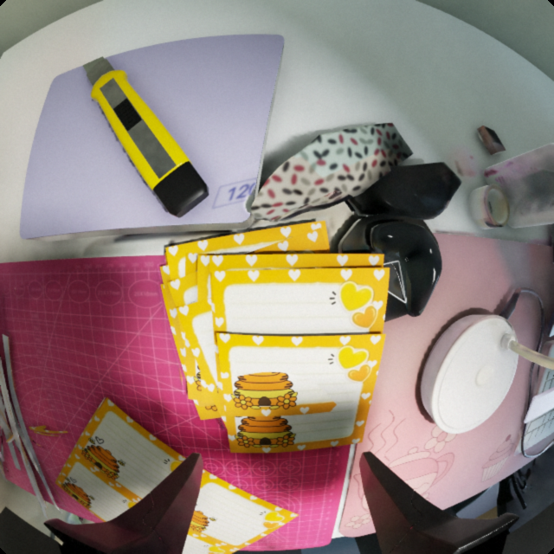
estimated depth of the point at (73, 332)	15.5 centimeters
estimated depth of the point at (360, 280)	13.7 centimeters
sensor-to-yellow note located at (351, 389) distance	15.3 centimeters
